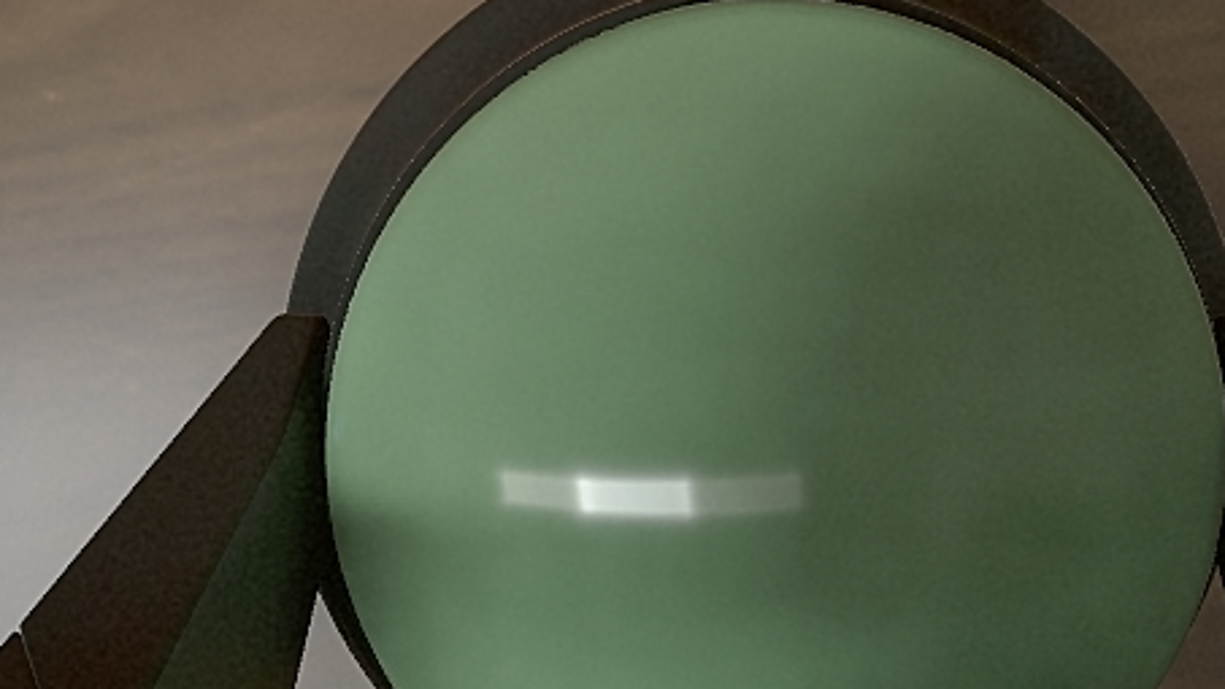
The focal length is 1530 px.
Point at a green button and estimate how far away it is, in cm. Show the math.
Pixel: (831, 385)
Endpoints: (327, 353), (1219, 353)
Size in pixels = 1219 − 327 = 892 px
Real size ≈ 6.7 cm
Depth = focal length × real size / size in pixels = 1530 × 6.7 / 892 = 11.5 cm
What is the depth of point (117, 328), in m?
0.200
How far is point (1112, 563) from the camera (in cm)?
11.2
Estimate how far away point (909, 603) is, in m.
0.108
